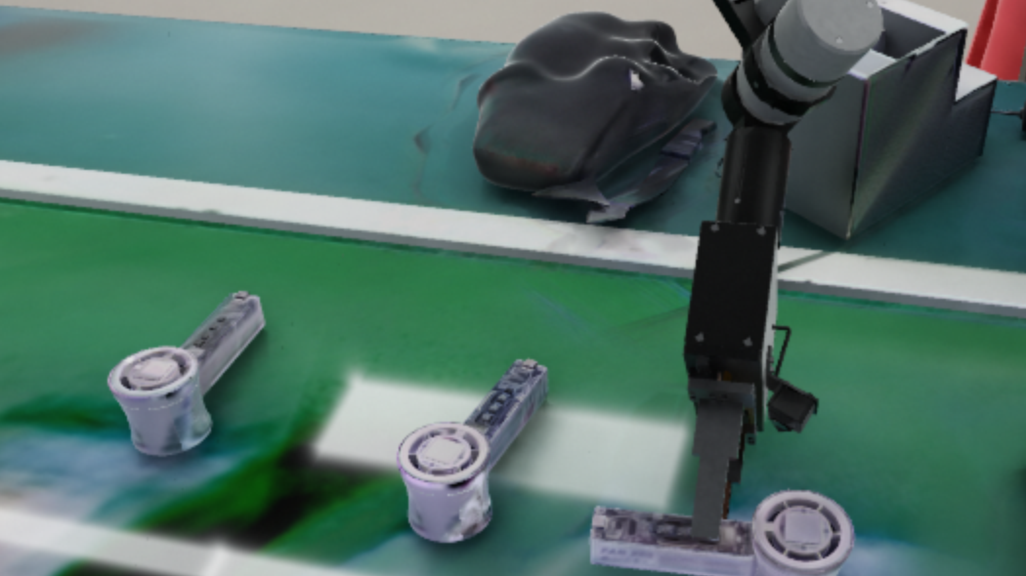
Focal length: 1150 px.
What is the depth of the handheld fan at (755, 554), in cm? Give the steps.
Real size ≈ 14.9 cm
Edges: (590, 554), (850, 554)
Size in the image = 850 - 590 = 260 px
Depth = focal length × real size / size in the image = 1150 × 14.9 / 260 = 65.9 cm
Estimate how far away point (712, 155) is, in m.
1.03
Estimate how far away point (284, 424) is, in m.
0.82
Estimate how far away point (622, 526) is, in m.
0.67
